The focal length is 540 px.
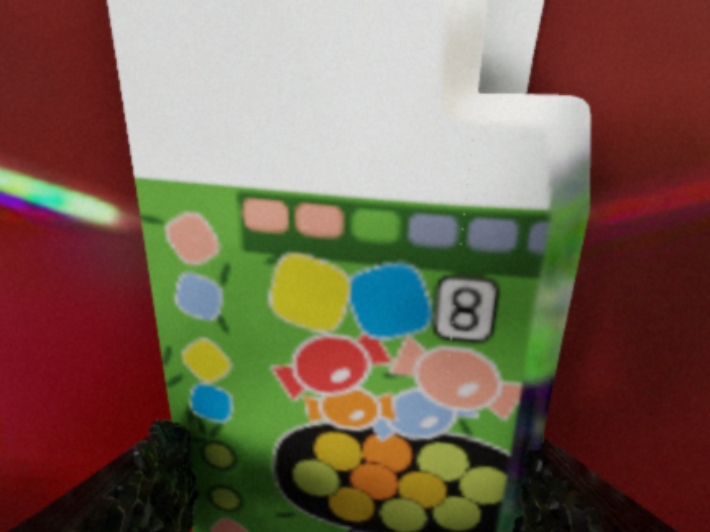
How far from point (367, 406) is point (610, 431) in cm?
8.1

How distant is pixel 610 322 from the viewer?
0.391ft

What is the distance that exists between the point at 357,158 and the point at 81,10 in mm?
56

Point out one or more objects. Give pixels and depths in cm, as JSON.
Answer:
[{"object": "flat green box", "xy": [391, 432], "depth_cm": 8.6}]

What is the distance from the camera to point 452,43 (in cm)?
6.4

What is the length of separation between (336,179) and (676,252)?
0.078m

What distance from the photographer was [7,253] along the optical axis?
0.109 m

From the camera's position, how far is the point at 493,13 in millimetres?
88

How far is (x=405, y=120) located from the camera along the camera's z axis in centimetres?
6.8

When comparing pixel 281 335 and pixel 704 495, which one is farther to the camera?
pixel 704 495

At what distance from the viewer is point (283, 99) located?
0.068m

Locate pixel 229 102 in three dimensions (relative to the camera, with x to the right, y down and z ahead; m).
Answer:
(-0.016, -0.021, 0.069)

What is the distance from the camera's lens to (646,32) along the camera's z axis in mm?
92

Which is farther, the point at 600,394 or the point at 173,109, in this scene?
the point at 600,394

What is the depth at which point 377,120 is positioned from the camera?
6.8 cm

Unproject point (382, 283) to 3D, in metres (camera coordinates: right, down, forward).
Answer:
(0.004, 0.003, 0.076)

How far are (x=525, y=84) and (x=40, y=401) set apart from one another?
0.419ft
